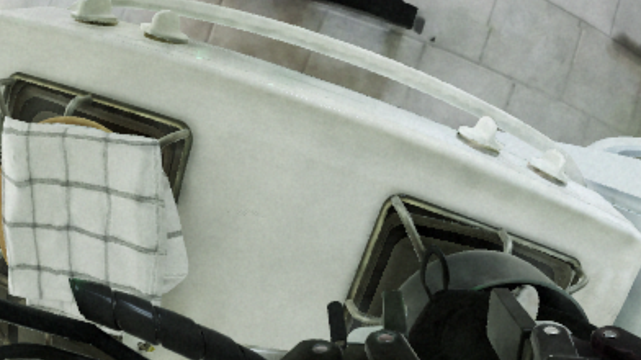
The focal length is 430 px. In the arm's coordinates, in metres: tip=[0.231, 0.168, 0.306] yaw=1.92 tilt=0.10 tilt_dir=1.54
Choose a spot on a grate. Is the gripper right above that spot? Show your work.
Grate: at (504, 238)
Where the gripper would land: (380, 202)
Error right in the picture ≈ 0.105 m
Error up in the picture ≈ -0.027 m
Picture right, in the arm's axes = (cos(yaw), sin(yaw)) = (cos(1.92), sin(1.92)) = (-0.342, 0.940)
Picture up, in the arm's axes = (-sin(yaw), cos(yaw)) = (-0.940, -0.342)
Move = error right × picture right + error up × picture up = 0.105 × (-0.342, 0.940) + (-0.027) × (-0.940, -0.342) = (-0.011, 0.108) m
New position = tip + move = (0.231, 0.168) + (-0.011, 0.108) = (0.220, 0.276) m
Distance to move = √((-0.011)² + 0.108²) = 0.109 m
Lined up (within 0.02 m)? 0.109 ≥ 0.02, so no
